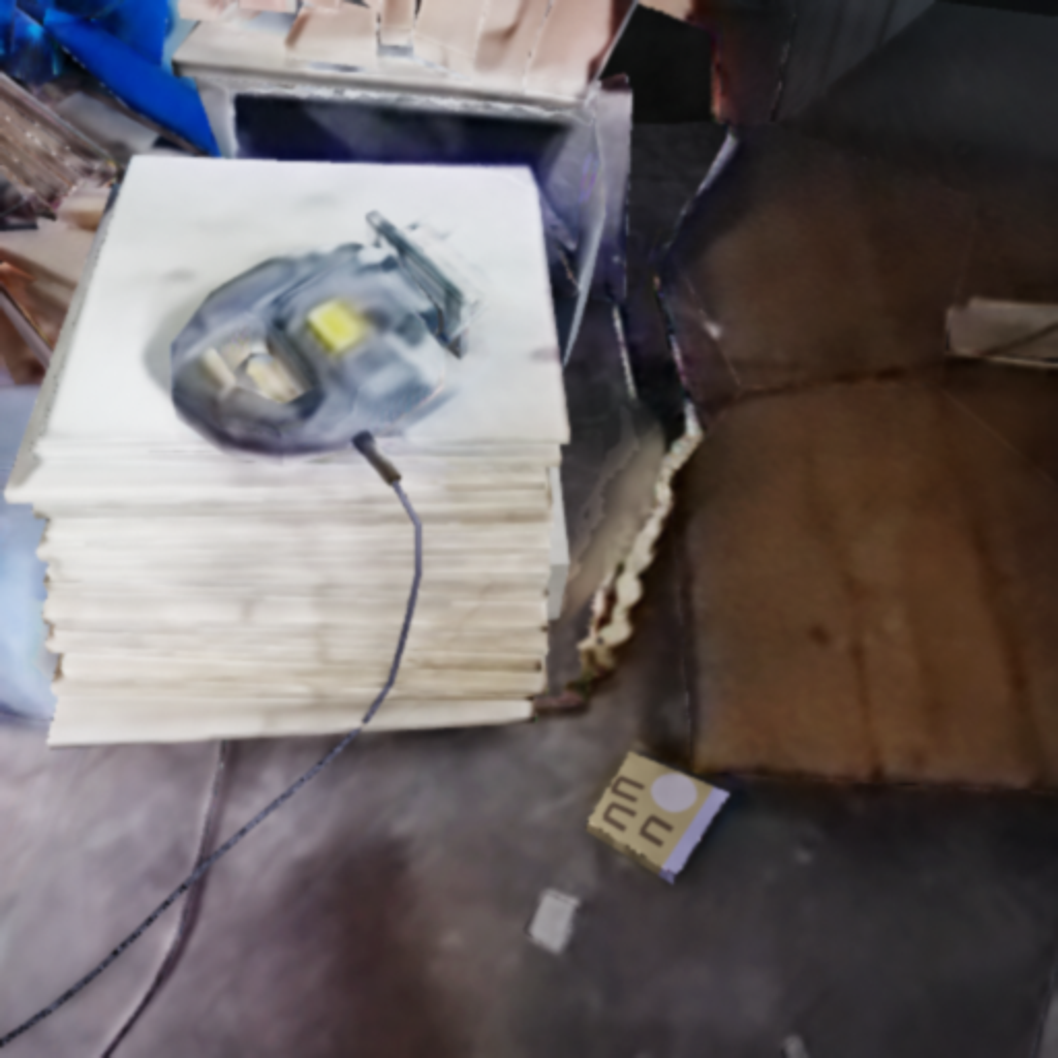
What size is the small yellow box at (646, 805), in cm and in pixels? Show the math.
Physical size ≈ 9.7 cm
Opposite edges: (610, 783), (700, 838)
Apparent size = √((700 - 610)² + (838 - 783)²) = 105 px
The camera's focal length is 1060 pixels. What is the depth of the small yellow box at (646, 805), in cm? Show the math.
Distance from the camera = focal length × physical size / apparent size = 1060 × 9.7 / 105 = 97.9 cm
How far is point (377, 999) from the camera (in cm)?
88.8
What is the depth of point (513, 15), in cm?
117.4
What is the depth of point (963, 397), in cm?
144.9
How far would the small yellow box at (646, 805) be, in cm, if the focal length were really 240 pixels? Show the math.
Distance from the camera = focal length × physical size / apparent size = 240 × 9.7 / 105 = 22.2 cm
